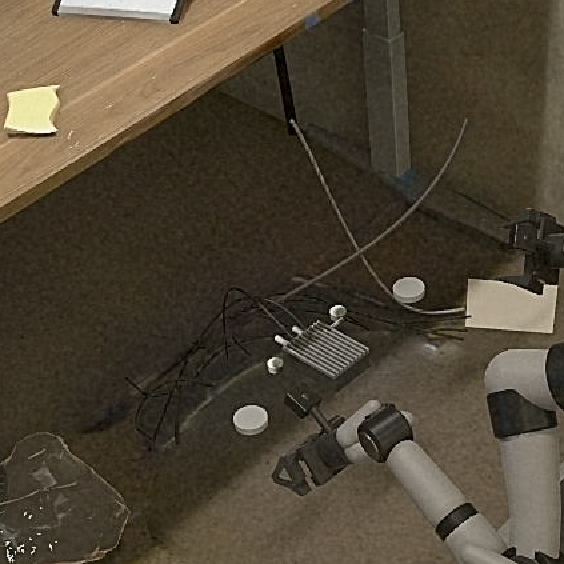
Operator: I'm trying to figure out if point (48, 482) or point (114, 138) is closer to the camera. Which? Return JSON.
Robot: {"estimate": "point (114, 138)"}
Operator: Along the viewing direction, how far away is point (423, 156) (feet)? Return JSON.
Robot: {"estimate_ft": 11.7}
Operator: What's the camera depth reading for point (320, 204) (feet)? Return JSON.
Robot: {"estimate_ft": 11.8}
Operator: Please determine whether point (524, 156) is closer to the camera than point (160, 131). Return JSON.
Robot: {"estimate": true}
Operator: I'd like the distance from the camera to point (551, 95). [feet] Return JSON.
Robot: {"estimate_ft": 10.4}
Operator: What is the distance between point (160, 131) and point (320, 204), measured point to point (feet)? Return JSON.
Robot: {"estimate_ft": 1.6}
Operator: Judging from the image, how far is point (423, 156) from point (524, 156) (feet)? Return JSON.
Robot: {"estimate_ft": 1.0}
